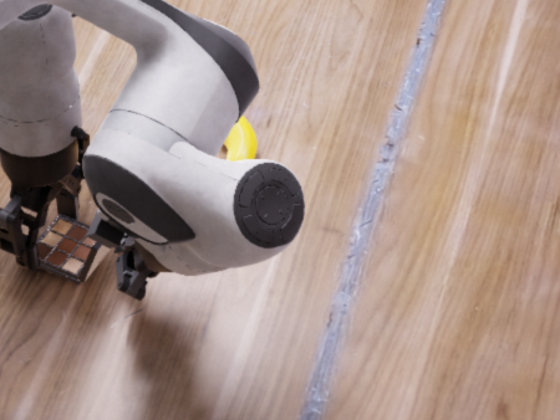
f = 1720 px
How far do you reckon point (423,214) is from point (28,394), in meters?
~0.45 meters
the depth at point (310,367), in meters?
~1.65 meters
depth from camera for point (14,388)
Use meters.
~1.63 meters
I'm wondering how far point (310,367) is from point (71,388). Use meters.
~0.23 meters
